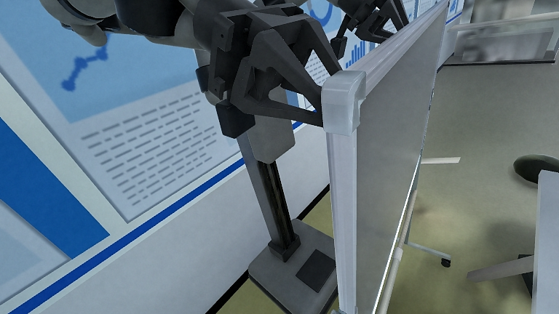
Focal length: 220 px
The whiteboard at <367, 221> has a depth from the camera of 265 mm.
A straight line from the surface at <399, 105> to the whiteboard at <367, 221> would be 165 mm long.
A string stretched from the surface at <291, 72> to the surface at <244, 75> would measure 37 mm.
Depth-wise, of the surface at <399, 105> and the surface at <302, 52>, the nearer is the surface at <302, 52>.
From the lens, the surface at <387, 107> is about 238 mm away.
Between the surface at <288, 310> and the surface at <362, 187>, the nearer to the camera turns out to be the surface at <362, 187>.
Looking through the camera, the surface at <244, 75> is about 165 mm away.
